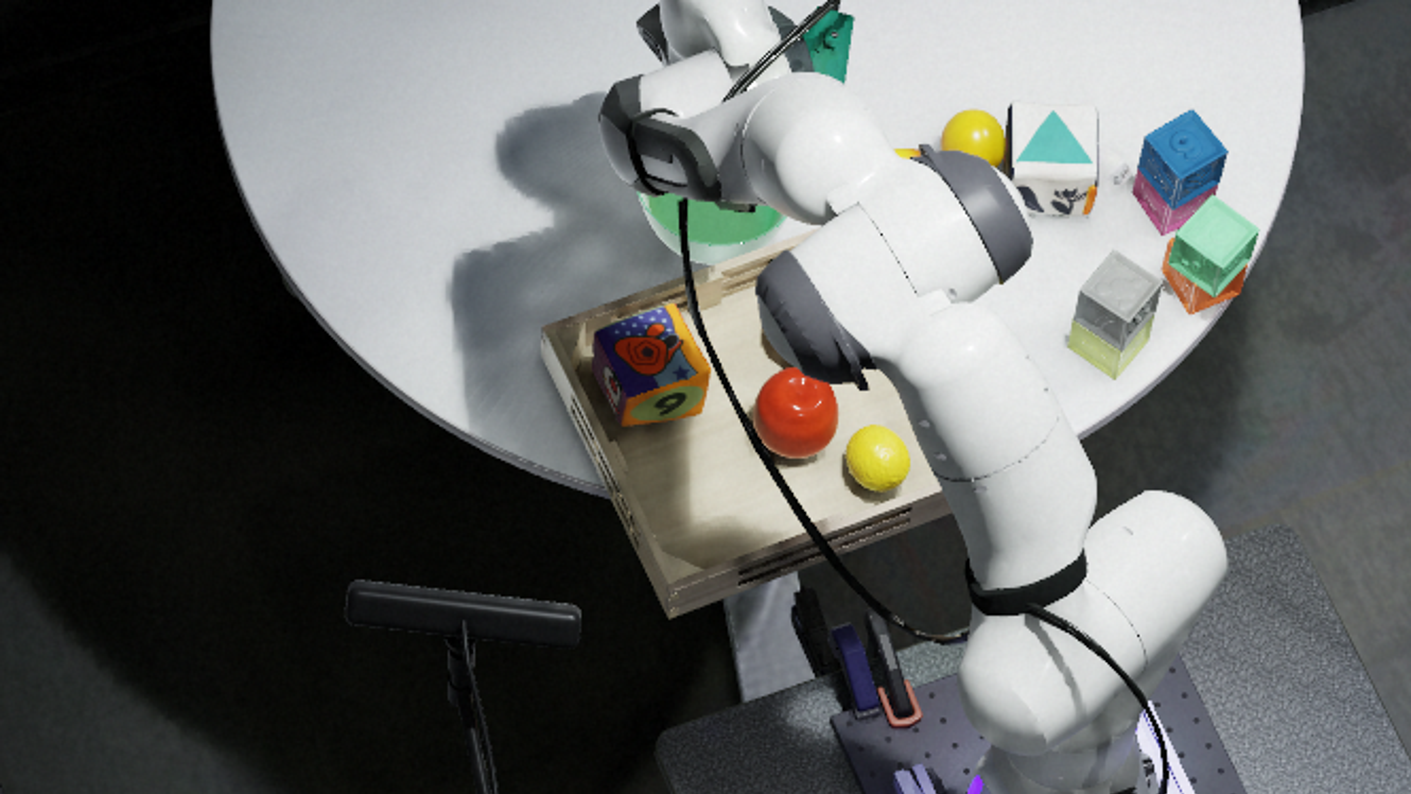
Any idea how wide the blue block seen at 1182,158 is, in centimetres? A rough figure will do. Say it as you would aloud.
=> eight centimetres
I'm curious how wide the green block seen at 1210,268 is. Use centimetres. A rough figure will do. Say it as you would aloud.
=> eight centimetres
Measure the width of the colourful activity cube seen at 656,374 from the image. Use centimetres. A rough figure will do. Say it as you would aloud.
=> nine centimetres
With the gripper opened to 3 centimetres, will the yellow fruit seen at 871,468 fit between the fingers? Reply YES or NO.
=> NO
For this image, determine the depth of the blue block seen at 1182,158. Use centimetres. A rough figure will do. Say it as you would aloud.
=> four hundred fifty-three centimetres
